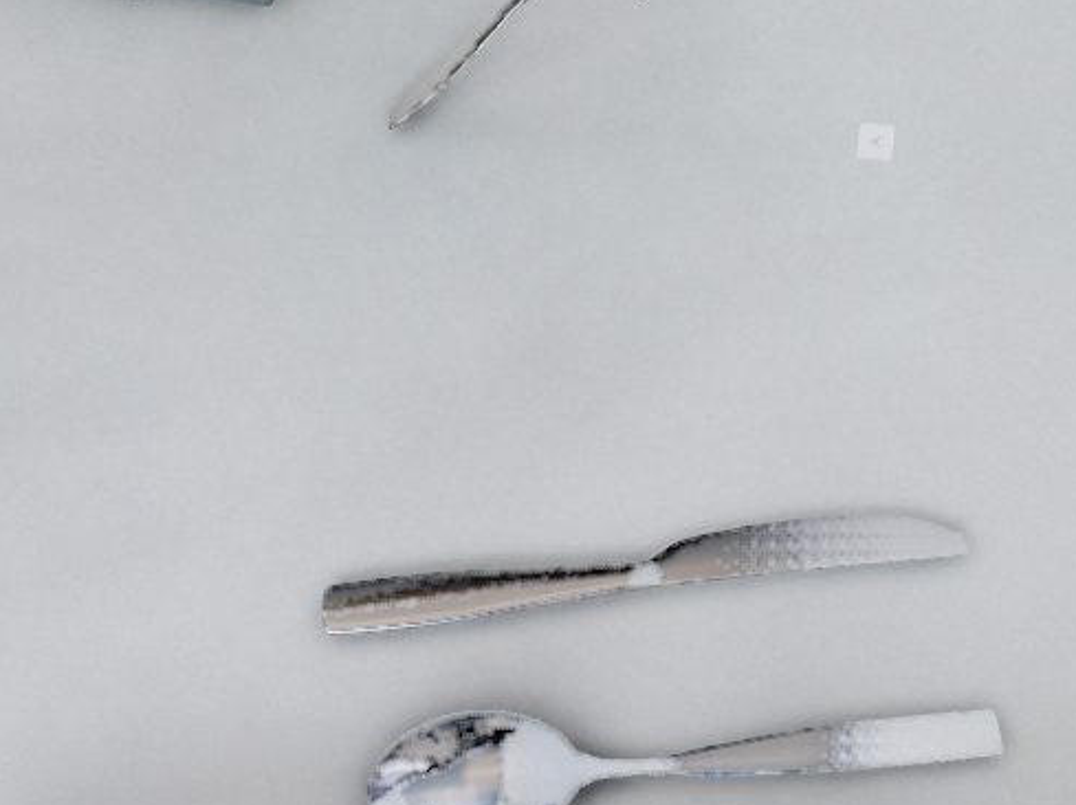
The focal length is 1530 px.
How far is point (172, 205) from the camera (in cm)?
63.0
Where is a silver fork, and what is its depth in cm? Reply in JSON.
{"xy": [452, 71], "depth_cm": 61.9}
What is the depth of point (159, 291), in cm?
60.8
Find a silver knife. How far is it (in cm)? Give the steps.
Pixel: (731, 553)
Opposite edges: (321, 612), (946, 527)
Span in pixels = √((946 − 321)² + (612 − 527)²) = 631 px
Physical span ≈ 22.2 cm
Distance from the camera = focal length × physical span / span in pixels = 1530 × 22.2 / 631 = 53.8 cm
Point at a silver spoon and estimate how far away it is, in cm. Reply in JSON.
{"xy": [526, 764], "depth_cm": 48.5}
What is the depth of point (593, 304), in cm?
60.1
